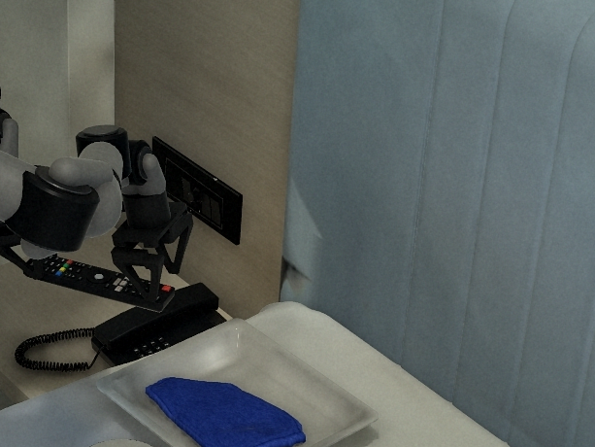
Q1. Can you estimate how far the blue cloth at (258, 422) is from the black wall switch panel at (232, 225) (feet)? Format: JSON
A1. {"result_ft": 1.7}

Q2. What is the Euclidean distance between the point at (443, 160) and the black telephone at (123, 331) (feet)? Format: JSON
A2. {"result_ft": 2.2}

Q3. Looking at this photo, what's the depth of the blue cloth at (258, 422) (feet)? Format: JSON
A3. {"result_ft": 6.9}

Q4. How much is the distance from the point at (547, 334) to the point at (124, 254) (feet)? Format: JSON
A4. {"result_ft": 1.8}

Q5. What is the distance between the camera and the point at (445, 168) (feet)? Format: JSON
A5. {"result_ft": 6.8}

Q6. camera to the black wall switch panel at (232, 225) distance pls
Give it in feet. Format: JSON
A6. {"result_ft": 8.4}

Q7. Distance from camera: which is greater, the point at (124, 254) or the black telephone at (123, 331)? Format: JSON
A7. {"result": "black telephone at (123, 331)"}

